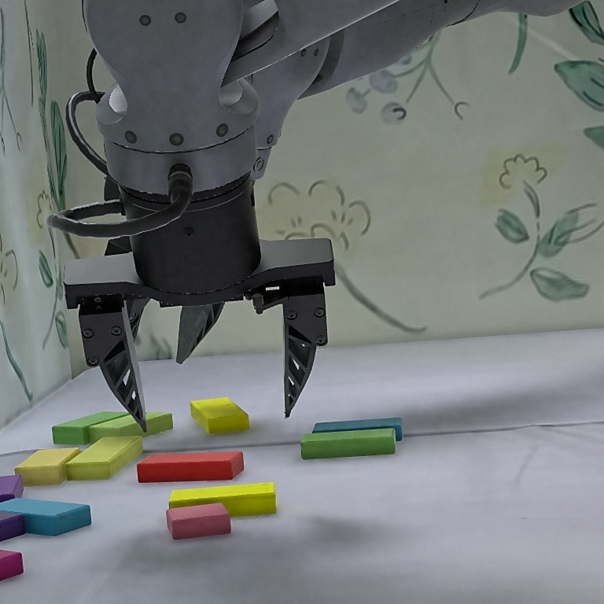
<question>I'd like the distance from the camera to pixel (354, 543). Report lengths in mm. Just the number.</question>
<answer>893</answer>
<question>What is the distance between the camera and pixel (351, 591), in mm? Just the number.</question>
<answer>801</answer>
<question>Which one is deeper in the image, the blue block @ (58, 518) or the green block @ (384, 445)?</question>
<answer>green block</answer>
